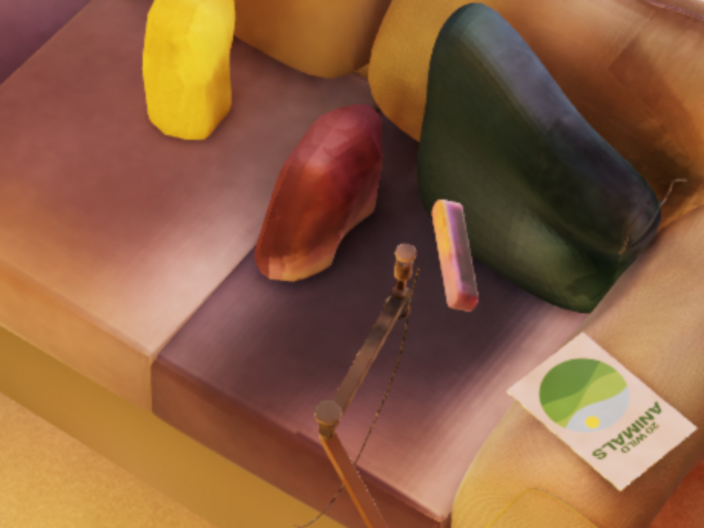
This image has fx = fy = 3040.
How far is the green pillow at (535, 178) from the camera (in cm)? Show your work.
True size ~ 41.1 cm
Endpoints: (427, 83), (631, 263)
Size in the image = sqrt((631 - 427)**2 + (263 - 83)**2) = 272 px
Distance = focal length * true size / size in the image = 3040 * 41.1 / 272 = 459.4 cm
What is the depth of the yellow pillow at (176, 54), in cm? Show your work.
True size ~ 13.5 cm
Endpoints: (143, 53), (228, 56)
Size in the image = sqrt((228 - 143)**2 + (56 - 53)**2) = 85 px
Distance = focal length * true size / size in the image = 3040 * 13.5 / 85 = 482.8 cm
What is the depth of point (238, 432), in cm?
462.0
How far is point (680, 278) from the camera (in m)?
4.497
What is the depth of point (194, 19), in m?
4.670
